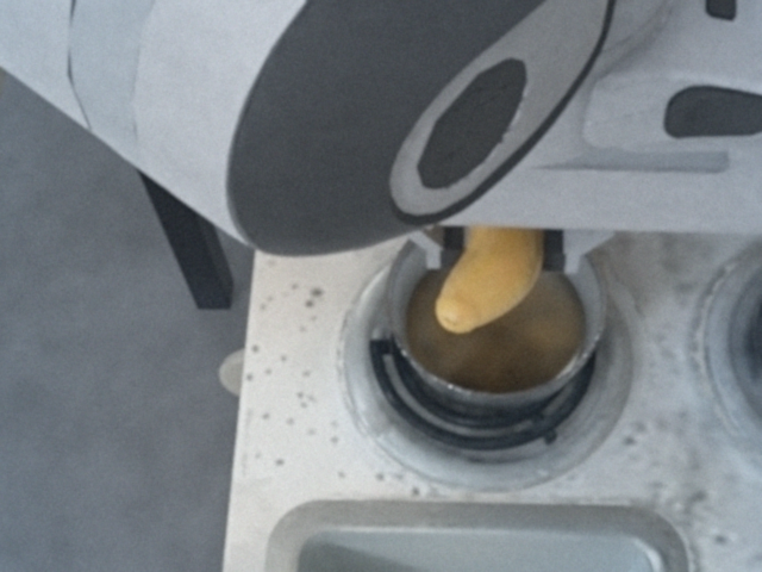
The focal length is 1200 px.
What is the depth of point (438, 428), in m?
0.516
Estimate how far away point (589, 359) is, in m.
0.527
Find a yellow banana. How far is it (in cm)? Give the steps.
Pixel: (467, 292)
Endpoints: (458, 262), (527, 293)
Span in the image = √((527 - 458)² + (293 - 262)²) = 76 px
True span ≈ 2.9 cm
Depth = focal length × true span / span in the image = 1200 × 2.9 / 76 = 45.8 cm
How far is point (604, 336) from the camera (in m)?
0.544
